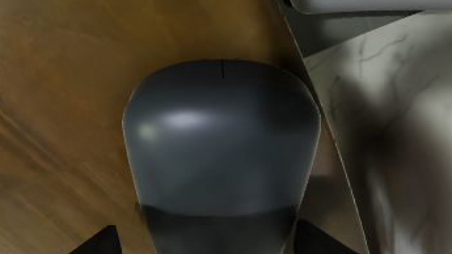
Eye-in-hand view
Hey, is the hand aimed at the spot at pixel (26, 177) to within about 3.3 cm? True or false? False
Hey, is the hand aimed at the spot at pixel (113, 130) to within about 3 cm? True or false? False
Approach-axis distance from fingertips to the spot at pixel (113, 130), please. Estimated 0.7 cm.
how far do the fingers have to go forward to get to the spot at pixel (26, 177) 1.4 cm forward.
